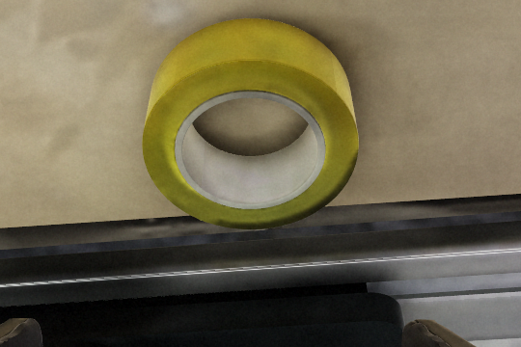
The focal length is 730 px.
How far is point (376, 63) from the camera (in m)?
0.17
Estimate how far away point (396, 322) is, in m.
0.20
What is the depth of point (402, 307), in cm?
21.5
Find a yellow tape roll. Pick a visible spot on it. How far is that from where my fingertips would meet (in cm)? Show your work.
Where the fingertips would meet: at (222, 308), depth ~ 14.0 cm
Yellow tape roll: at (233, 51), depth ~ 14.7 cm
Forward = object depth - fingertip depth = 14.7 - 14.0 = 0.7 cm
Right of the fingertips ~ 0.2 cm
Down from the fingertips ~ -5.0 cm
Straight-line distance = sqrt(forward**2 + right**2 + down**2) = sqrt(0.7**2 + 0.2**2 + (-5.0)**2) = 5.1 cm
